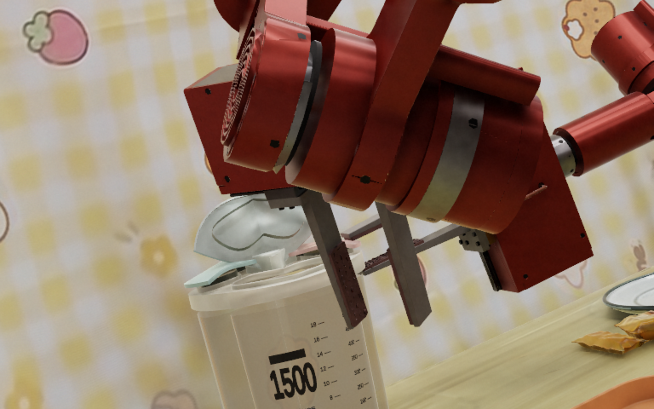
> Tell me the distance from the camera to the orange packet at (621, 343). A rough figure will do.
42 inches, roughly.
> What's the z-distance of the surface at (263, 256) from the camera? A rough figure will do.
I'd say 38 inches.
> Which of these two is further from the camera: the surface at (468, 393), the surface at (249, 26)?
The surface at (468, 393).
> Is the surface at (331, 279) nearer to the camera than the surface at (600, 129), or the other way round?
Looks like the surface at (331, 279).
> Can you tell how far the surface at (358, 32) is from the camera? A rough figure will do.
Around 22 inches.
